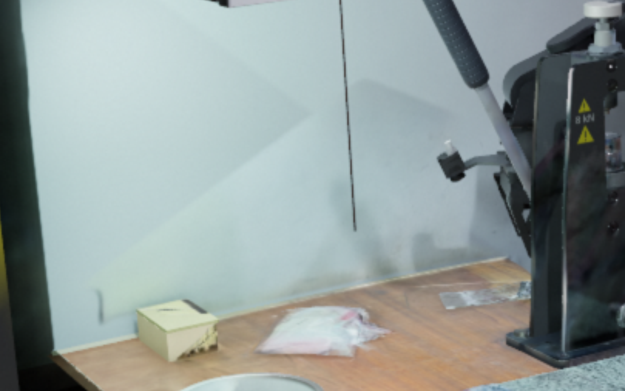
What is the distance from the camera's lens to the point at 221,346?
76.30 inches

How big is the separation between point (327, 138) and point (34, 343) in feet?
1.342

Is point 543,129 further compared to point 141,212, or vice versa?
point 141,212

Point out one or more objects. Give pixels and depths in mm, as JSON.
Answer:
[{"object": "black lever press", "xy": [597, 226], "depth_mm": 1809}]

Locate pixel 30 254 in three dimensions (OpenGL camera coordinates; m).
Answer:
(-0.304, -0.063, -1.920)

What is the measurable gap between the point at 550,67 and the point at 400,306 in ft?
1.200

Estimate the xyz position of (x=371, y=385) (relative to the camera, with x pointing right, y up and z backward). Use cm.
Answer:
(5.9, -19.1, -179.1)

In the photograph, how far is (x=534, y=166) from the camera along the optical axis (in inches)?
72.06

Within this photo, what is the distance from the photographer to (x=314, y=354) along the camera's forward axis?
74.52 inches

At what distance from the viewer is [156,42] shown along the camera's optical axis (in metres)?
1.939

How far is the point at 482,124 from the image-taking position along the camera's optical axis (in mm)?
2150

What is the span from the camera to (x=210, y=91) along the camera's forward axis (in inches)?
77.92

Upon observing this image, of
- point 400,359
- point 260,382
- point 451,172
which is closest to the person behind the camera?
point 260,382

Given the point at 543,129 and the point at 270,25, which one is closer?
the point at 543,129

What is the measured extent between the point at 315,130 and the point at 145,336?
30.9 centimetres

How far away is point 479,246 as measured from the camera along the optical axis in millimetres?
2181

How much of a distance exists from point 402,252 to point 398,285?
0.044 metres

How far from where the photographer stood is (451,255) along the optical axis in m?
2.165
